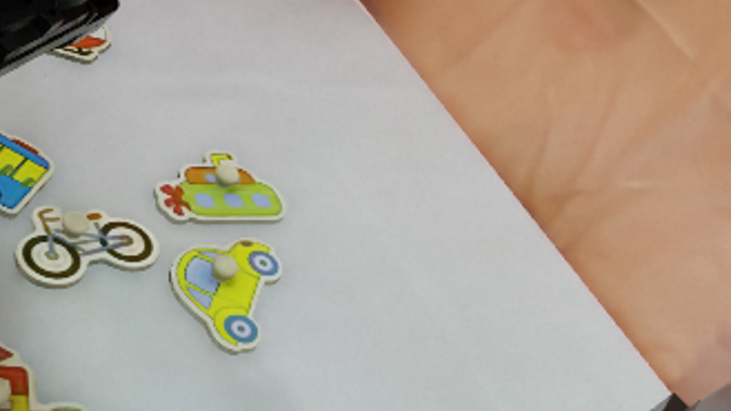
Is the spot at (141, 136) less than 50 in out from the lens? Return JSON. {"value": true}
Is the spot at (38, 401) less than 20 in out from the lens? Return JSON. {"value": true}
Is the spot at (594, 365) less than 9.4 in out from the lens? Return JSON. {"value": false}
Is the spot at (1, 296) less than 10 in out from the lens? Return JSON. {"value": false}
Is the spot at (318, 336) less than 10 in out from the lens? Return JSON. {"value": false}
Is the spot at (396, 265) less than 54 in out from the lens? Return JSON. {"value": true}
